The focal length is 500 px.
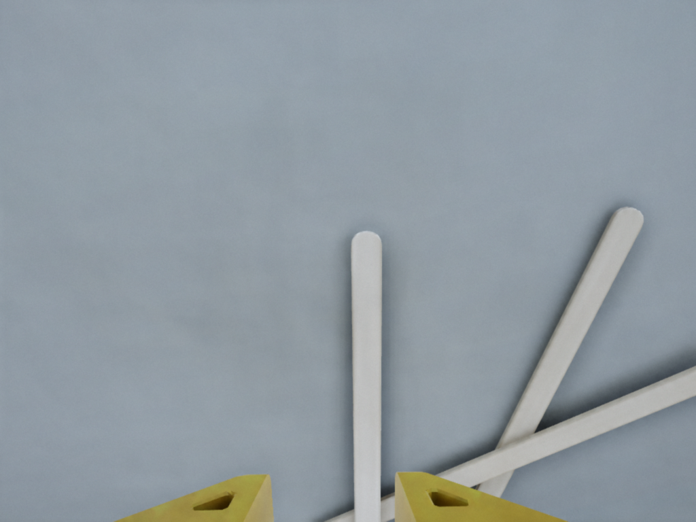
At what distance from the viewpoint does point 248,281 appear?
0.359 feet

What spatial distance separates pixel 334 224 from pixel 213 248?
1.05 inches

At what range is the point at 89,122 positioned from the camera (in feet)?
0.324

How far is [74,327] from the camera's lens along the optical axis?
11.3cm

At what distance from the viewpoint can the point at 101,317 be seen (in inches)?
4.42

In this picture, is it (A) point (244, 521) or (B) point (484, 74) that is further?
(B) point (484, 74)

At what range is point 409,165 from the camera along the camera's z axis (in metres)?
0.101

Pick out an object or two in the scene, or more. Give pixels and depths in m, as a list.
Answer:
- stick (371, 505): 0.123 m

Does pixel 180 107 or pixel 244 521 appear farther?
pixel 180 107

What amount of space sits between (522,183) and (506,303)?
0.027 m

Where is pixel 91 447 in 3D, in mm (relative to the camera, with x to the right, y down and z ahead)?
(-64, 46, 124)

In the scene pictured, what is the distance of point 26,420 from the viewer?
4.78 inches

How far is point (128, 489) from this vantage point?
5.04 inches

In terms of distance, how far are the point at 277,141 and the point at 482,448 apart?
88 mm

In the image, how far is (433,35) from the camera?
0.093m

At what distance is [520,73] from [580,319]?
0.054 m

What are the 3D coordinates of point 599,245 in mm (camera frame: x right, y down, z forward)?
(53, -3, 104)

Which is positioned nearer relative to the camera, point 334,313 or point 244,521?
point 244,521
